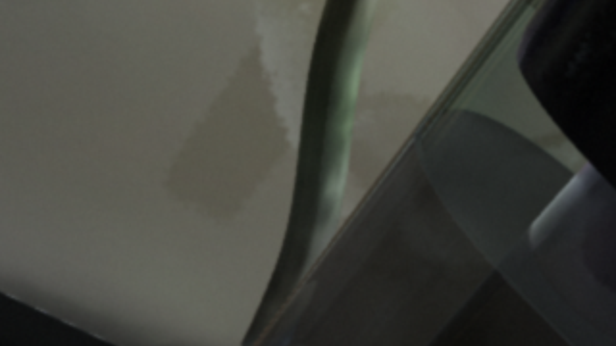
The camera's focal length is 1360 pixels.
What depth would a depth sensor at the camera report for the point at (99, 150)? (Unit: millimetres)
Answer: Close to 548 millimeters.
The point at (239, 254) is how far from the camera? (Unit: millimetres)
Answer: Looks like 550 millimeters.
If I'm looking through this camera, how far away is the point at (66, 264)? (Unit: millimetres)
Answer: The point at (66, 264) sits about 489 millimeters away.
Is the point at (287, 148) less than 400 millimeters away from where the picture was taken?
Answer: No.
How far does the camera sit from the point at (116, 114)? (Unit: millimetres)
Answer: It's roughly 573 millimeters from the lens.
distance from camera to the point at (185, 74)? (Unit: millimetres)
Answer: The camera is 626 millimeters from the point at (185, 74).
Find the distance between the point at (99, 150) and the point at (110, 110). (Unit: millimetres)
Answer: Around 30 millimeters, point to point.
